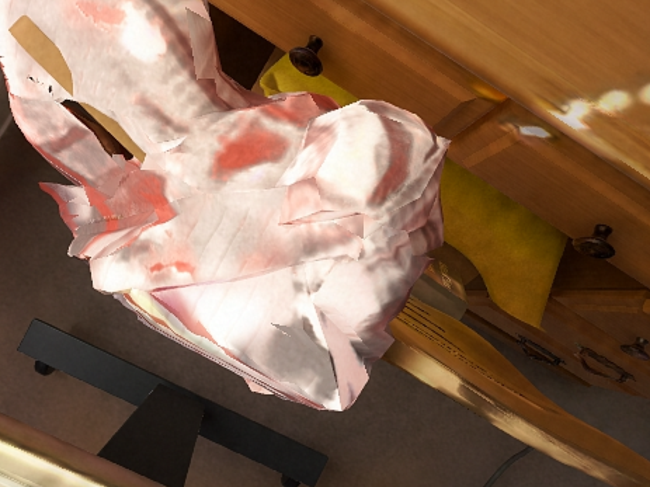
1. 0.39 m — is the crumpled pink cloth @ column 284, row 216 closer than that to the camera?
yes
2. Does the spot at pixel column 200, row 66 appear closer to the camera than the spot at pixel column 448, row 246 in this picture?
yes
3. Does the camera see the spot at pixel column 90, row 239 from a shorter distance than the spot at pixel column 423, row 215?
no
